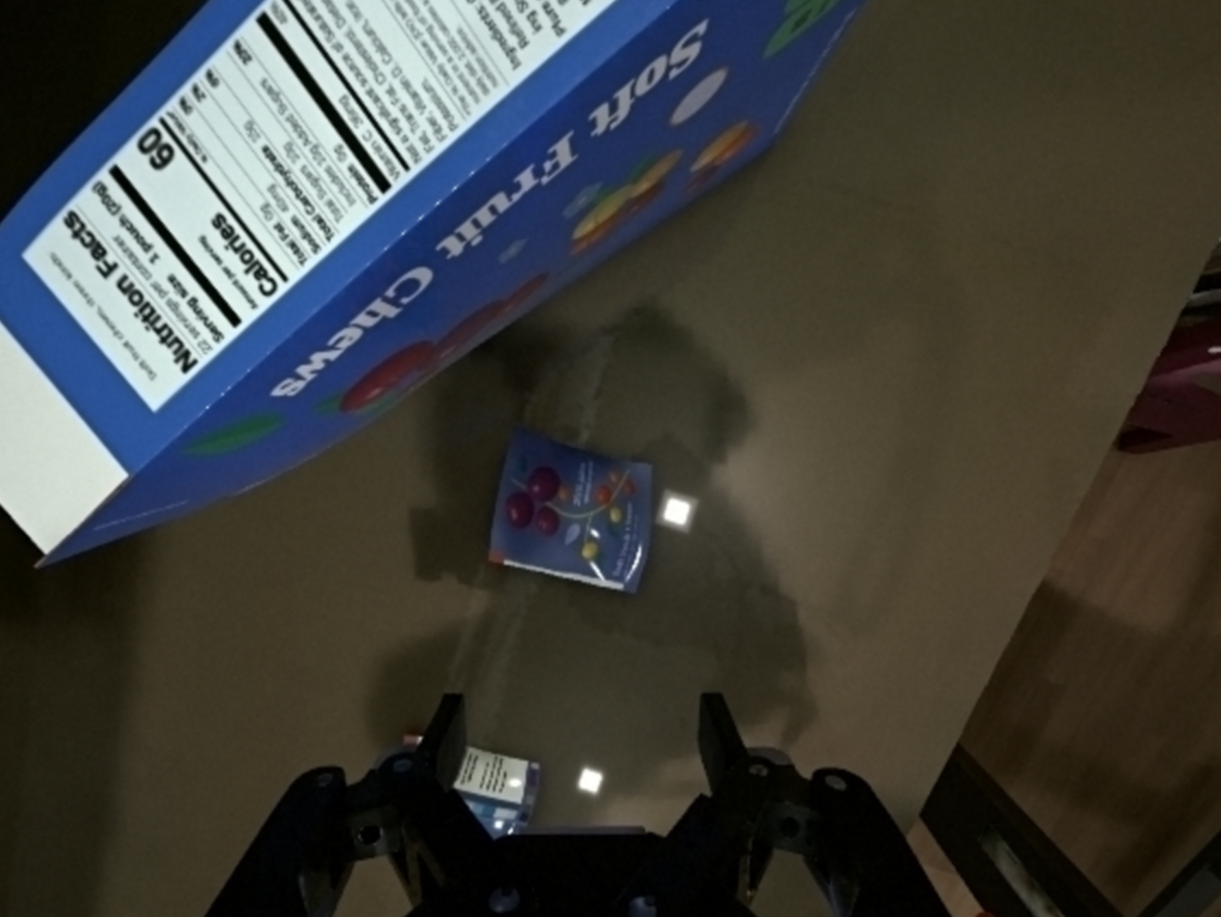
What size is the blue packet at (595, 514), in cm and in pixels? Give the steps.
Physical size ≈ 7.8 cm
Opposite edges: (497, 492), (649, 526)
Size in the image = sqrt((649 - 497)^2 + (526 - 492)^2) = 156 px
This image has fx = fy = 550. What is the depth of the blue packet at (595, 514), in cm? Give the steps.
Distance from the camera = focal length * physical size / size in the image = 550 * 7.8 / 156 = 27.5 cm
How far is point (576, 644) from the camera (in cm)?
30.1
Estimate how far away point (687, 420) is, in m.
0.273
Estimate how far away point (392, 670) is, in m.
0.312
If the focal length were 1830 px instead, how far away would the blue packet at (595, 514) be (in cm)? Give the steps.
Distance from the camera = focal length * physical size / size in the image = 1830 * 7.8 / 156 = 91.5 cm
